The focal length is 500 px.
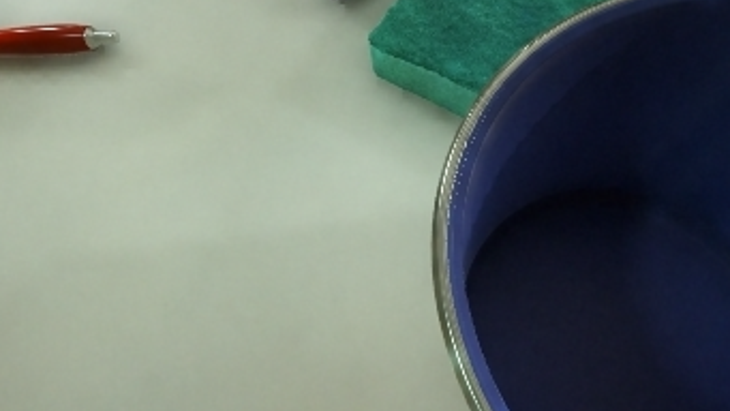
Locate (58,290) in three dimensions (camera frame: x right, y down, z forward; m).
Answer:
(-0.109, 0.029, 0.177)

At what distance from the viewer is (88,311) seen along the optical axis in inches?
6.79

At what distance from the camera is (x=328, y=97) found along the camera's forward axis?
0.189 meters

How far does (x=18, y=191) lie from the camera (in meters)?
0.194

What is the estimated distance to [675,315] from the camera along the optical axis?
145mm

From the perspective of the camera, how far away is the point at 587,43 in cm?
8.8

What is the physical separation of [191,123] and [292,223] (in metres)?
0.062

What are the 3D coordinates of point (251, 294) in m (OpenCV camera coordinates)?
(-0.038, 0.029, 0.167)

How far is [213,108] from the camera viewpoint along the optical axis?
0.641 ft

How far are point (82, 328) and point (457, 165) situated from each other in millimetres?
152

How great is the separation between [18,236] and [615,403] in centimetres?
20.8

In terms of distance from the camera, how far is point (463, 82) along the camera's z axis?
0.521ft

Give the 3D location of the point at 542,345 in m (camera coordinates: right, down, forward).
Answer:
(0.050, 0.039, 0.147)

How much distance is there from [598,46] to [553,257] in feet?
0.261

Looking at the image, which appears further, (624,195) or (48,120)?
(48,120)

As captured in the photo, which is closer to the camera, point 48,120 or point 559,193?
point 559,193

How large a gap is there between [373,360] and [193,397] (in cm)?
5.7

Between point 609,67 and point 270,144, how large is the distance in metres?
0.121

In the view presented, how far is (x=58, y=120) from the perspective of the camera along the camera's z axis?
204 mm

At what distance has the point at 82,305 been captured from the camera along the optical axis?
0.174 metres

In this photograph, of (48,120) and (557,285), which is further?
(48,120)
